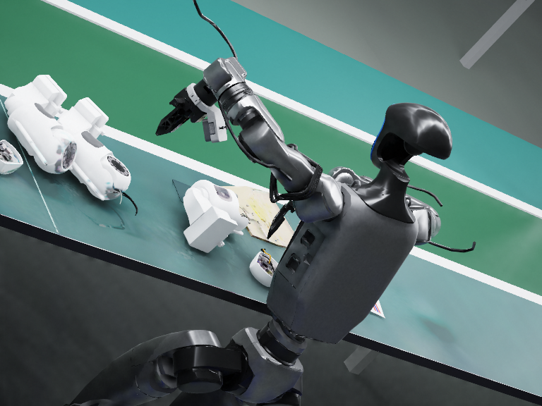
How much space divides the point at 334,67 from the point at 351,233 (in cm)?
168.9

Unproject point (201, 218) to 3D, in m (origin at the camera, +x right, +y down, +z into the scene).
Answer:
(-0.133, 0.030, 4.219)

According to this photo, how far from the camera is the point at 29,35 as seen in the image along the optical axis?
14.605ft

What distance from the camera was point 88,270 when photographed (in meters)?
5.65

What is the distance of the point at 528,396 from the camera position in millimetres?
4932

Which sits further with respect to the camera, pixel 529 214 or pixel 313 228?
pixel 529 214

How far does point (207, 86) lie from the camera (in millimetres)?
3999

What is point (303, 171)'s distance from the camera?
12.965 feet

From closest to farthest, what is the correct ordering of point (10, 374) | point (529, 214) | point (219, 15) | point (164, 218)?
1. point (164, 218)
2. point (10, 374)
3. point (219, 15)
4. point (529, 214)

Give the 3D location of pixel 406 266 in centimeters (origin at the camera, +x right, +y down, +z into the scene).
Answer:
(30.6, 14.4, 496.8)

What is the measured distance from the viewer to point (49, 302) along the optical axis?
537.5 centimetres

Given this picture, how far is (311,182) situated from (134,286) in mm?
1873

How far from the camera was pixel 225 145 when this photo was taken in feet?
15.58

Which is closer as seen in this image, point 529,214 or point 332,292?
point 332,292

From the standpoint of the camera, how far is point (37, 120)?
13.138 feet

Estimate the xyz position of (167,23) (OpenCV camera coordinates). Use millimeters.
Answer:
(-237, -412, 5059)

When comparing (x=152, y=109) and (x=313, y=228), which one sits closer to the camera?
(x=313, y=228)

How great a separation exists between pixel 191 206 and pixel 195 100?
31.5 centimetres

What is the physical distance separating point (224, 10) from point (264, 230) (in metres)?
1.02

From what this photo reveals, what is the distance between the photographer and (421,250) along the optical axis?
511.4 centimetres

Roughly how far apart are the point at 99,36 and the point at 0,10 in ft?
1.07

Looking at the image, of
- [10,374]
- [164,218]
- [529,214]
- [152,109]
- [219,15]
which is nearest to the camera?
[164,218]

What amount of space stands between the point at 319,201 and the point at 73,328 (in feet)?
4.95
